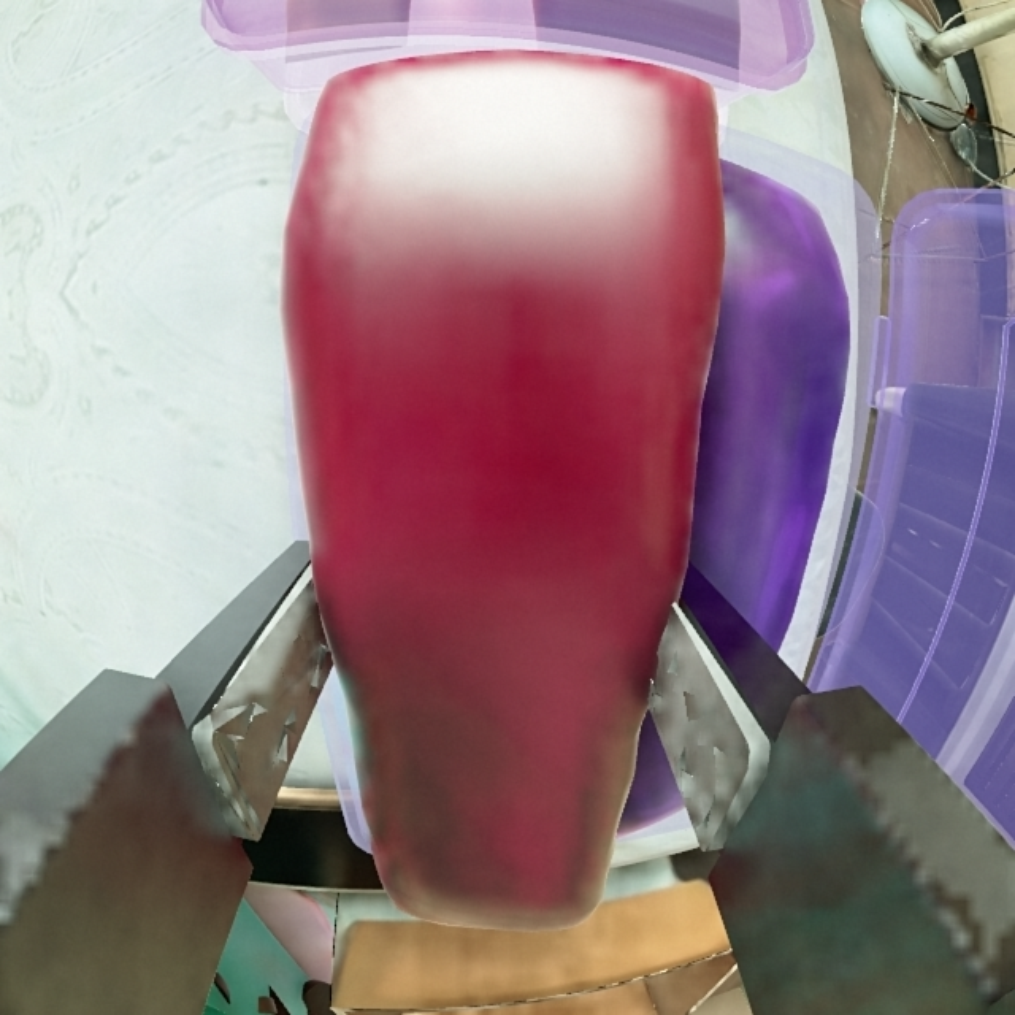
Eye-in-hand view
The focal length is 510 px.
The breadth of the shiny red packet seen at (544, 517) is about 4.2 cm.
